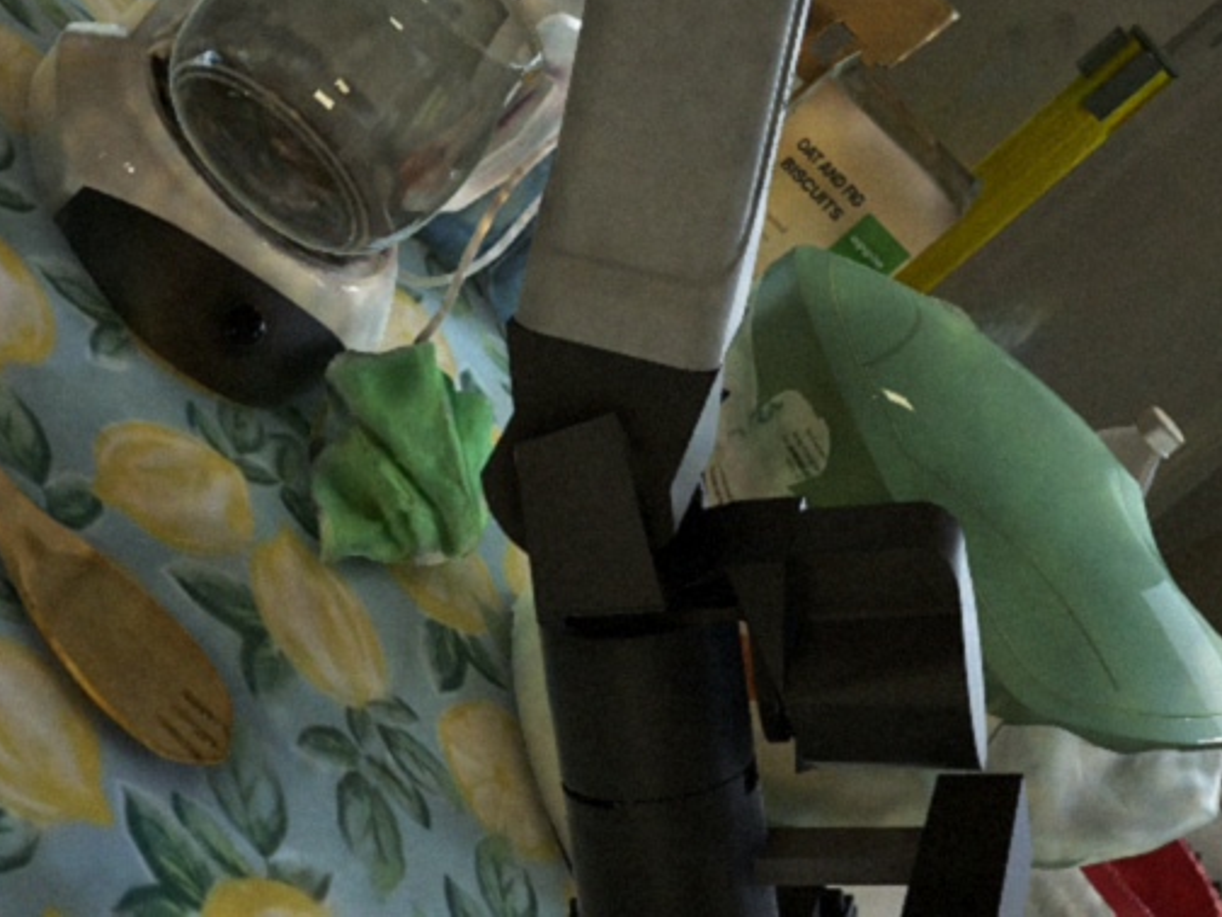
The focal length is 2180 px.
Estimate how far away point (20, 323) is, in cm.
86.4
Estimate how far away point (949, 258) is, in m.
2.527
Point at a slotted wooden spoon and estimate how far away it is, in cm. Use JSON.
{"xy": [73, 612], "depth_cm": 75.1}
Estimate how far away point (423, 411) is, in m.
0.954
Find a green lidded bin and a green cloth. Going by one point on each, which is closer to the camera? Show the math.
Green lidded bin: at (1133, 670), depth ≈ 80.7 cm
Green cloth: at (398, 505), depth ≈ 93.3 cm
Compare the depths: 80.7 < 93.3
Closer: green lidded bin
